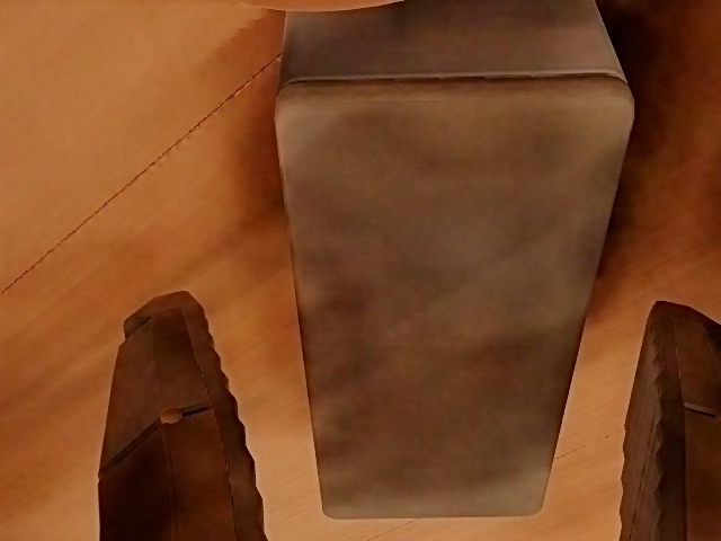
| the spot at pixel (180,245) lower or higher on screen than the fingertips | higher |
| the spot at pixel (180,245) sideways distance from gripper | 2 inches to the left |
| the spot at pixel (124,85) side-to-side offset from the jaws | 2 inches to the left |
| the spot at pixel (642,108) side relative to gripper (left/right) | right |
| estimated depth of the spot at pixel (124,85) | 6 inches |
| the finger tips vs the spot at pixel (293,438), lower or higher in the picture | higher |
